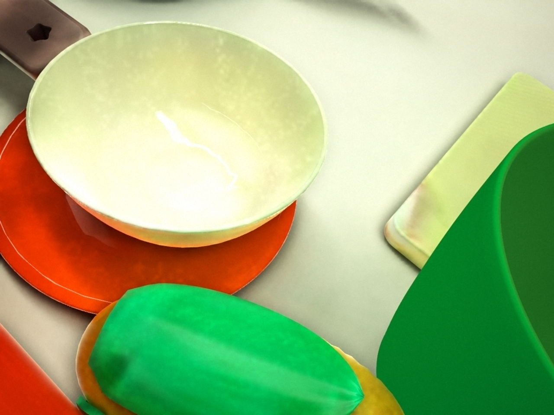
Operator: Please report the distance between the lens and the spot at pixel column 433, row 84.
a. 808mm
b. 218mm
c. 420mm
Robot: b. 218mm
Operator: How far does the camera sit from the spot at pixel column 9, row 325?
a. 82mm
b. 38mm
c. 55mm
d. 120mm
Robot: d. 120mm
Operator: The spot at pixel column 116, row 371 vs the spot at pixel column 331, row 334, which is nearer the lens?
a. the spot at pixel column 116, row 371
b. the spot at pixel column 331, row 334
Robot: a. the spot at pixel column 116, row 371
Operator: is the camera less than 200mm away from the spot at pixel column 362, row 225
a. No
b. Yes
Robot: b. Yes
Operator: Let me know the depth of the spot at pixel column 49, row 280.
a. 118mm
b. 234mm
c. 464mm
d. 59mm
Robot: a. 118mm
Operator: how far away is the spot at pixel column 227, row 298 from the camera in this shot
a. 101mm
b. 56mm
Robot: a. 101mm
